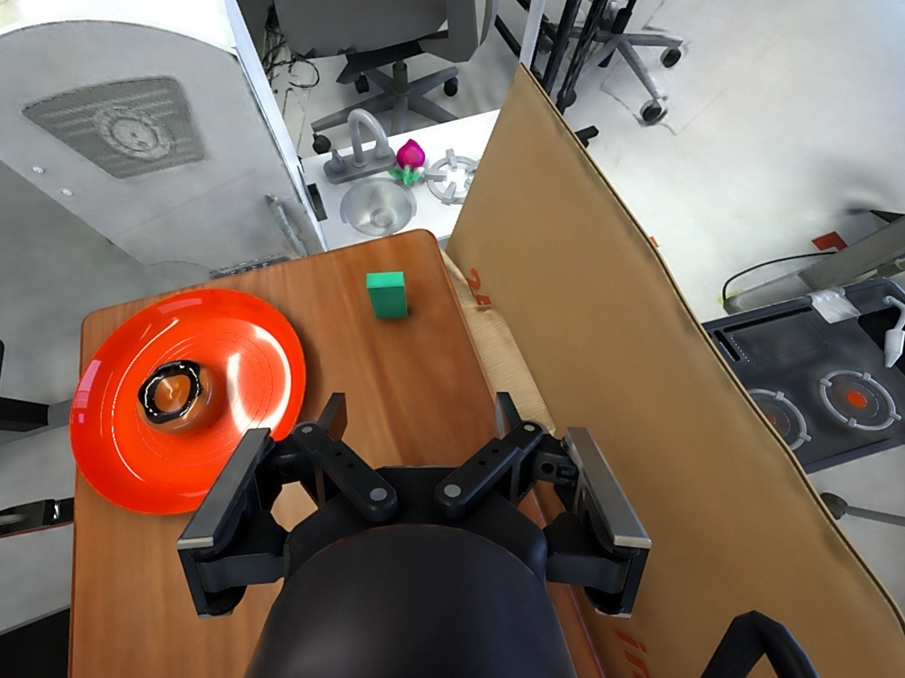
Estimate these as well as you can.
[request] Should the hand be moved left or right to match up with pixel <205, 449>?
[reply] left
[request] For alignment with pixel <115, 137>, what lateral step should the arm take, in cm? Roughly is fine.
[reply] left: 31
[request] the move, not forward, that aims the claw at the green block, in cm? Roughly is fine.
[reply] left: 2, up: 5
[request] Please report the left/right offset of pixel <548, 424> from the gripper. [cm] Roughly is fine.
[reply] right: 10
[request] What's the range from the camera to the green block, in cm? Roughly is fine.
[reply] 28
